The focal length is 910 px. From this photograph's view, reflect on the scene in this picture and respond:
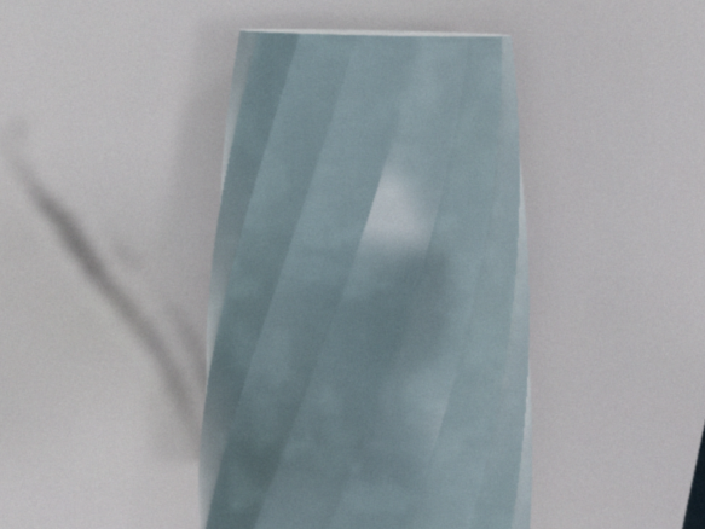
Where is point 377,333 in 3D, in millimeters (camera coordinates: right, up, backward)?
(5, -14, -178)

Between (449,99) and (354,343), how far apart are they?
0.166 ft

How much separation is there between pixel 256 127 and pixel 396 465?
0.073m

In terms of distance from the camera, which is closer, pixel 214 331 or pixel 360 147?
pixel 360 147

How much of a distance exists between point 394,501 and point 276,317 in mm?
45

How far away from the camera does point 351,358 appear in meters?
0.179

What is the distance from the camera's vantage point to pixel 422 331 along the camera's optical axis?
7.05 inches

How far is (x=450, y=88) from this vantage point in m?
0.174

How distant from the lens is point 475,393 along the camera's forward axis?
0.187m

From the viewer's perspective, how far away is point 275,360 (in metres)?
0.184

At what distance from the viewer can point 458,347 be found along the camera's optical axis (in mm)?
182

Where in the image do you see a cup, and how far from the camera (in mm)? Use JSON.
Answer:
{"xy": [335, 216], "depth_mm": 175}

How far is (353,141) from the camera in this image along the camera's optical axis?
6.79 inches

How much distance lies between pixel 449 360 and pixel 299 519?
4.6 cm

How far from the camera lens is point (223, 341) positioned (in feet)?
0.642

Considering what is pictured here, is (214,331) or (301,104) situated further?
(214,331)

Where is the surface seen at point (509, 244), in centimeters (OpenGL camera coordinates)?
(3.3, 0.4, -19.0)
